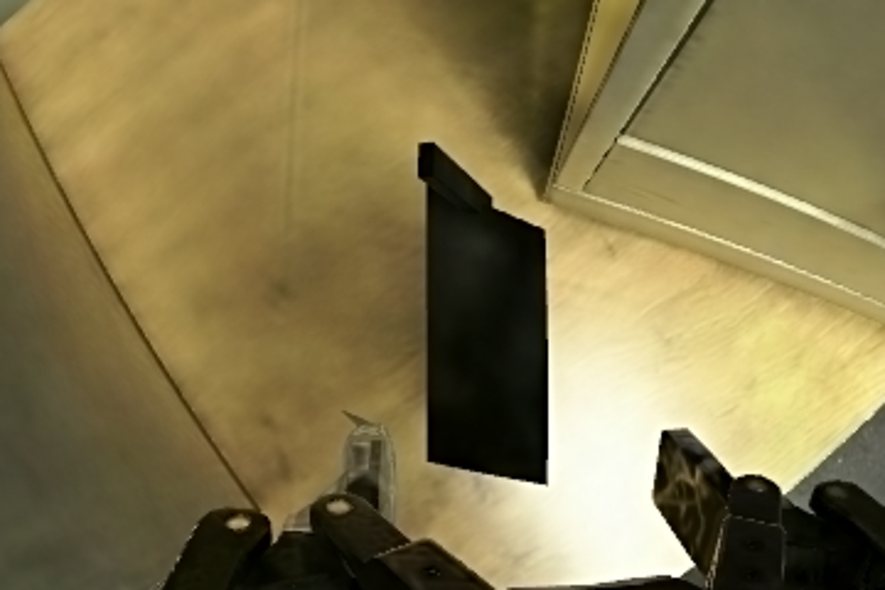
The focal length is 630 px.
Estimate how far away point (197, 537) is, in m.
0.101
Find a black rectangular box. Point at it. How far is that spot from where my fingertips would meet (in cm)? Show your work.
Where the fingertips would meet: pixel (516, 444), depth: about 16.9 cm
Black rectangular box: pixel (492, 308), depth: about 22.2 cm
Ahead = object depth - fingertip depth = 22.2 - 16.9 = 5.3 cm
Right of the fingertips: about -0.1 cm
Down from the fingertips: about -3.9 cm
Total distance = sqrt(ahead^2 + right^2 + down^2) = sqrt(5.3^2 + (-0.1)^2 + (-3.9)^2) = 6.6 cm
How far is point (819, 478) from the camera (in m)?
1.191
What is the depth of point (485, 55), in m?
0.376
